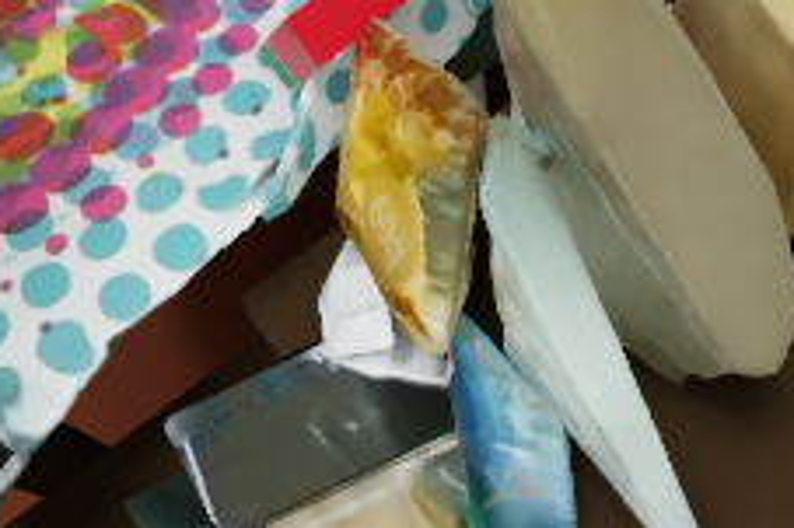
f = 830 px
In the real world, the longest dimension of the yellow snack bag at (414, 264) is about 11.6 centimeters.
Of the pale bag at (547, 333) and the yellow snack bag at (414, 264), the one sitting further away is the yellow snack bag.
